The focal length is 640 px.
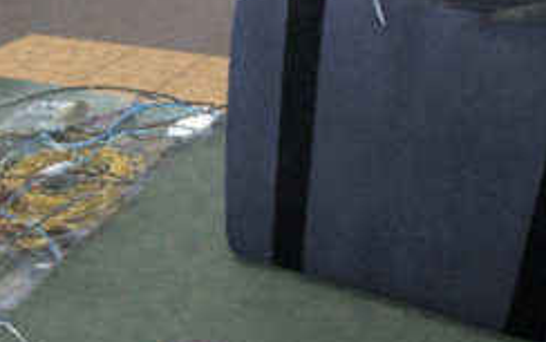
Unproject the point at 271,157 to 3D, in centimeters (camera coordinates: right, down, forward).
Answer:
(-0.3, -1.6, 75.5)

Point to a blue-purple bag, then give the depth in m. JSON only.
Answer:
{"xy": [473, 144], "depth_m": 0.668}

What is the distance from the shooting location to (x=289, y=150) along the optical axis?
0.743 metres

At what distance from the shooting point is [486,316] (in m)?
0.746

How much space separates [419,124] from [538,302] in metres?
0.220

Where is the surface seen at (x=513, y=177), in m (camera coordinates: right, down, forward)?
(0.228, 0.005, 0.666)

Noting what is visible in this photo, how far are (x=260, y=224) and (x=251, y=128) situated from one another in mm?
127

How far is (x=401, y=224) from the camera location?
0.734 m

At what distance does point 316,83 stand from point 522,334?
0.343 meters

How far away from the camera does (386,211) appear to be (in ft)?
2.408

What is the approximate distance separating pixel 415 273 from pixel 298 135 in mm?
200

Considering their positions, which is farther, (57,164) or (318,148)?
(57,164)

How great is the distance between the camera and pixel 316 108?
71.0cm

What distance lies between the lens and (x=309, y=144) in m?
0.730

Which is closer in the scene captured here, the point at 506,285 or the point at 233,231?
the point at 506,285

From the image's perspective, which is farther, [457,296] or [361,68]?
[457,296]

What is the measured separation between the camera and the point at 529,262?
2.291ft

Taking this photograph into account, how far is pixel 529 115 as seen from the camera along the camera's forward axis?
637 millimetres
